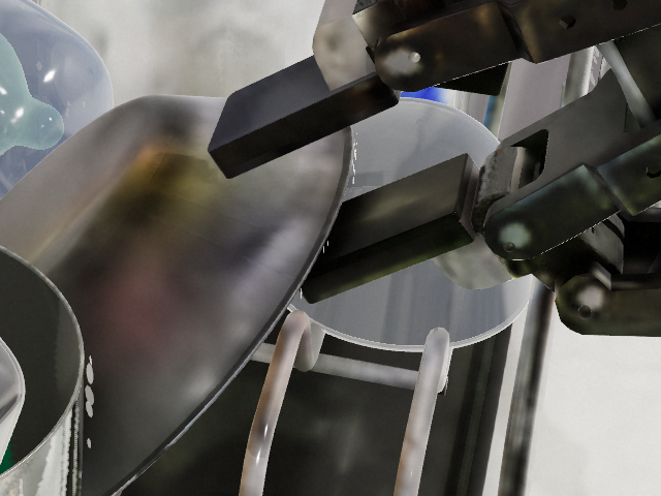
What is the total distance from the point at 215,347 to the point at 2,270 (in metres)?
0.052

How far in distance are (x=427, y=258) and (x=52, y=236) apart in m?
0.075

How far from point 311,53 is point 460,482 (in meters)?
0.117

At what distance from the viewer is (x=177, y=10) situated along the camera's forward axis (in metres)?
0.451

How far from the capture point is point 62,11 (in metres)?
0.469

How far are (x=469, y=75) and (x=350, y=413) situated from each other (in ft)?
0.339

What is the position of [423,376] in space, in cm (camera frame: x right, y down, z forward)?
(1.9, 2.6, 39.6)

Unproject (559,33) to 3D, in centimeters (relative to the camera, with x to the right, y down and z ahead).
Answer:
(3.7, -3.5, 31.7)

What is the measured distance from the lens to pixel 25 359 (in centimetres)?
31.8

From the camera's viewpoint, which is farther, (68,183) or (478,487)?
(478,487)

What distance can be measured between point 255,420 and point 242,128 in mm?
67

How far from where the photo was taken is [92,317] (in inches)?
13.87

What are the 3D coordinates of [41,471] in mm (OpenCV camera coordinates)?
(-41, 32, 276)

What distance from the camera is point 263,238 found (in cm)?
36.0

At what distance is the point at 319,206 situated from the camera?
1.204 feet

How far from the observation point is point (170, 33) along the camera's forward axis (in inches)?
17.91

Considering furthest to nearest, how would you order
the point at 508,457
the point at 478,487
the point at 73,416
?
the point at 478,487
the point at 508,457
the point at 73,416

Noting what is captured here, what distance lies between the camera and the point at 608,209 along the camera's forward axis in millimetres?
339

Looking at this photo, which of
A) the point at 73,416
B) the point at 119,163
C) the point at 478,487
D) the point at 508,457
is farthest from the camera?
the point at 478,487

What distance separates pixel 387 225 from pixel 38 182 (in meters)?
0.094

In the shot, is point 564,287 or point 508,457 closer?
point 508,457

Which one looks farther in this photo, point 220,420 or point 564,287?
point 220,420

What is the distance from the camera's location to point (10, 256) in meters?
0.308
